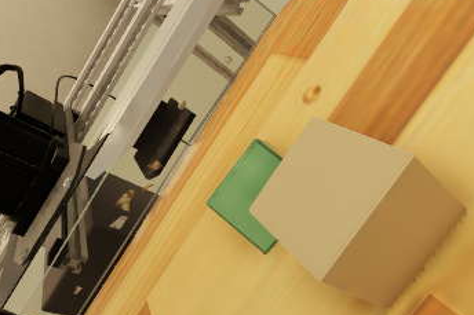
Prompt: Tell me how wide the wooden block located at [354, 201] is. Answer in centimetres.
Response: Approximately 4.0 centimeters.

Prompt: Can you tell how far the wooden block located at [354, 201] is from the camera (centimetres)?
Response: Approximately 6.6 centimeters.

